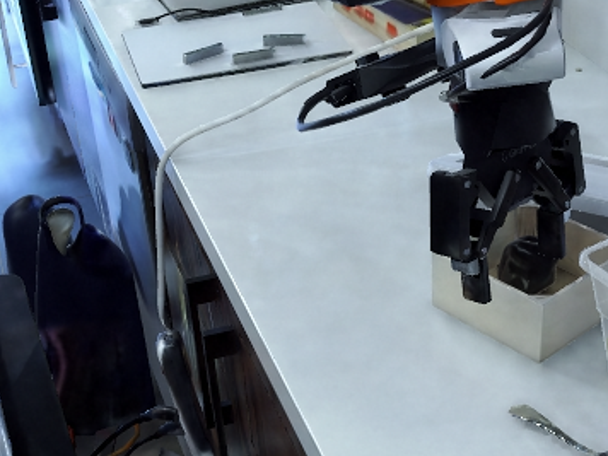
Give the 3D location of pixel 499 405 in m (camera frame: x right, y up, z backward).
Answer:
(0.165, -0.150, -0.996)

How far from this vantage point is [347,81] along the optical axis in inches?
33.47

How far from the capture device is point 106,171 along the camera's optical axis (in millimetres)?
2272

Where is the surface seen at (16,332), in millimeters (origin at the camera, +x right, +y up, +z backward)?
(-310, -112, -1288)

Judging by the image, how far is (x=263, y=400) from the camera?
1218 mm

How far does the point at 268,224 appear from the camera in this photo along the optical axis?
4.173 feet

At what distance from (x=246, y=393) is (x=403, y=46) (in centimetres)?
56.6

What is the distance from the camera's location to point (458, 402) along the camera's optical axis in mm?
1004

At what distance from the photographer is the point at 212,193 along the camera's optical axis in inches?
52.62

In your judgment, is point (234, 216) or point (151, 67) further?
point (151, 67)

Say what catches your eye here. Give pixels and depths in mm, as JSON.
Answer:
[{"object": "white board", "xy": [161, 52], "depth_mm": 1675}, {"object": "white power cord", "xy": [181, 140], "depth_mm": 1402}]

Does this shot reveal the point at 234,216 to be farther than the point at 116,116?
No

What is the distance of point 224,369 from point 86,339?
78.9 cm

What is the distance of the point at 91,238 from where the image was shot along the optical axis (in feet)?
6.981

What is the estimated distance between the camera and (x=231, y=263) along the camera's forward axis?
121.1 cm

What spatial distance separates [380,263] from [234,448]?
1.434ft

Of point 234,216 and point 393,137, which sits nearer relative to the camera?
point 234,216

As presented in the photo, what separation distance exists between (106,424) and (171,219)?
788 mm
